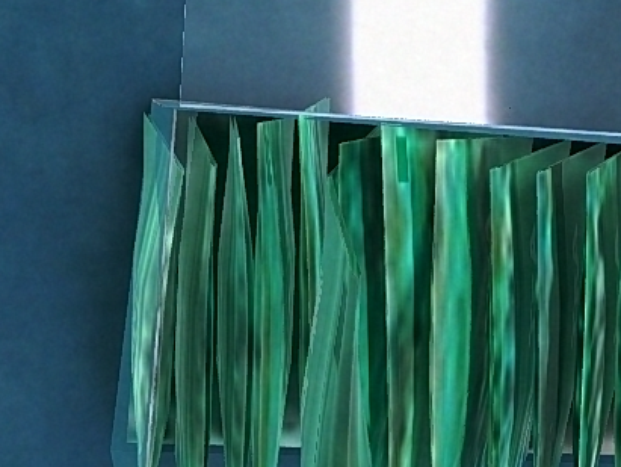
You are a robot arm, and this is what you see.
- the surface at [526, 366] camera depth: 29.1 centimeters.
- the surface at [64, 86] distance from lens: 31.4 centimeters.
- the surface at [278, 315] camera distance: 25.2 centimeters.
